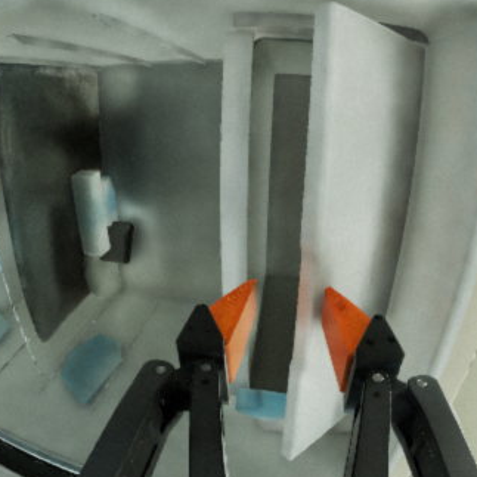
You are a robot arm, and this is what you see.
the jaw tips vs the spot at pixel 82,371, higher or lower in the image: higher
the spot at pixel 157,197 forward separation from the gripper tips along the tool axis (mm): 326
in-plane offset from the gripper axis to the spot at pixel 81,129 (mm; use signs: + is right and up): -304, 92
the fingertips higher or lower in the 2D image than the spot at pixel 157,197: lower
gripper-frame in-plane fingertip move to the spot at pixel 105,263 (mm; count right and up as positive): -312, -132
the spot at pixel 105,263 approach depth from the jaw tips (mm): 283
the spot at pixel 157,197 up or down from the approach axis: down
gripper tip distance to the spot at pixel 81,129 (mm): 413
